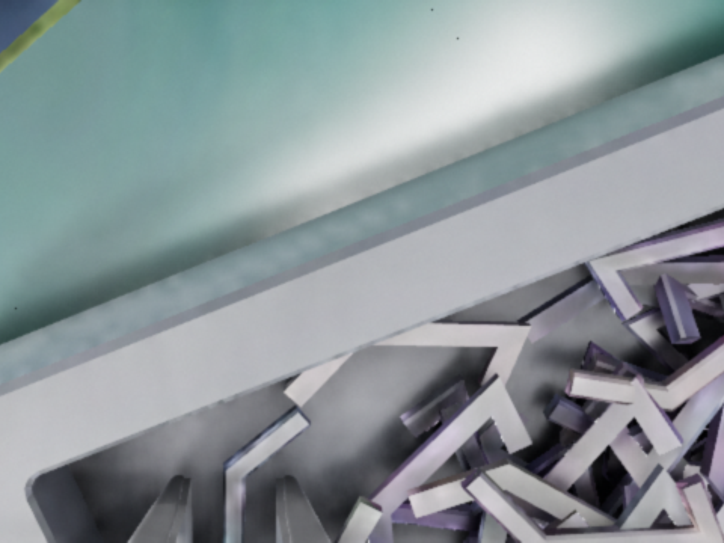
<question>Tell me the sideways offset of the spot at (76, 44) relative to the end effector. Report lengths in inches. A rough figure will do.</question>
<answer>Left 1in</answer>
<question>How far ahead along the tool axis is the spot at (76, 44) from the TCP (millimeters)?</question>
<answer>13mm</answer>
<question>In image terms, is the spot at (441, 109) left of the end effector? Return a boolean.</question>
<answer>False</answer>
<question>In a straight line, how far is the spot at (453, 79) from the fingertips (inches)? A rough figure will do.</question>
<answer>3in</answer>
